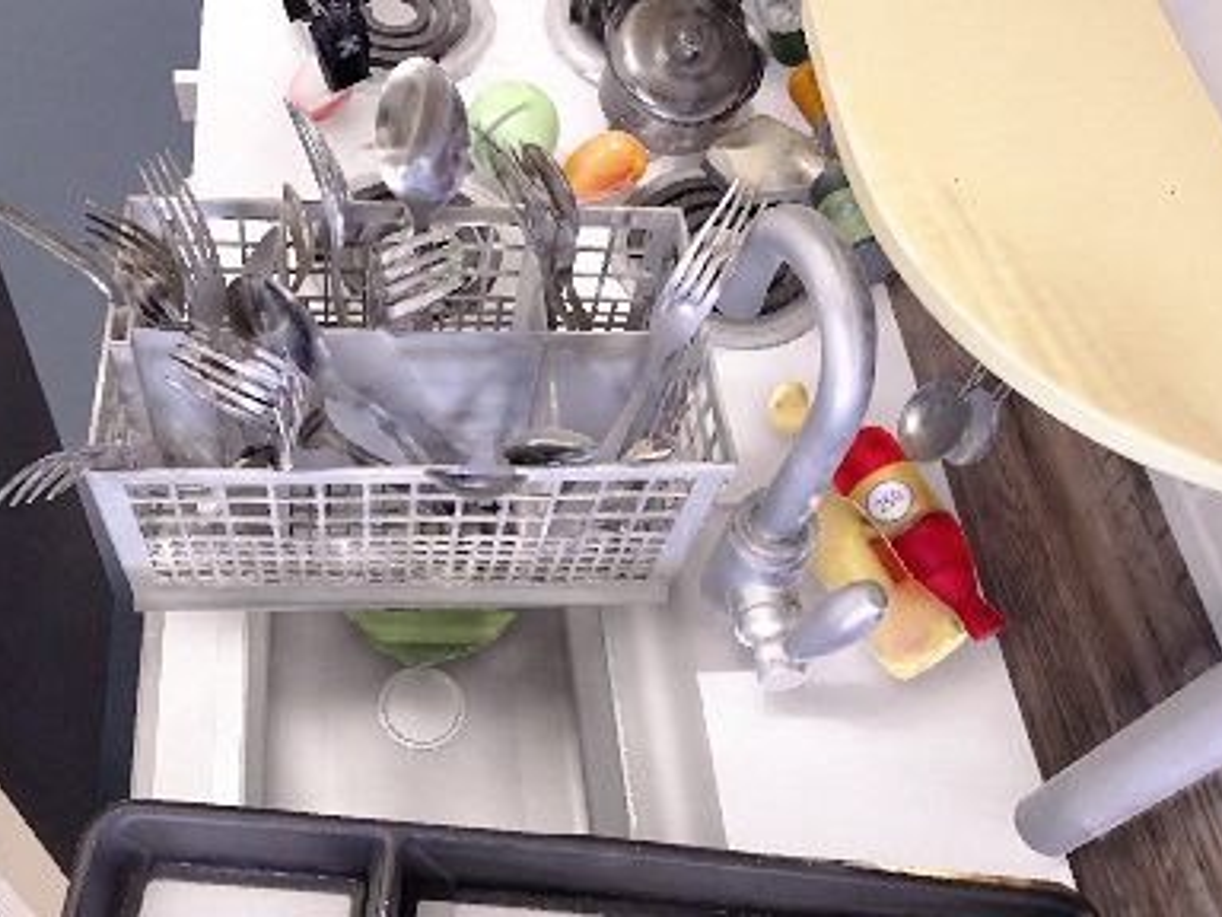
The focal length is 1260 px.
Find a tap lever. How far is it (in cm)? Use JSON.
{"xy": [832, 628], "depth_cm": 49.1}
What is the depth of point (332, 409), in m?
0.54
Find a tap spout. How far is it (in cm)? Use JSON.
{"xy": [851, 351], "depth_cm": 43.8}
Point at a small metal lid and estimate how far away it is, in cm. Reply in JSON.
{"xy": [676, 49], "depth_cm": 69.4}
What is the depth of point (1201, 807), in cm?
44.1
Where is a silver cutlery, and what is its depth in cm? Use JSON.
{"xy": [373, 275], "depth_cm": 47.2}
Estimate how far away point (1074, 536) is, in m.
0.51
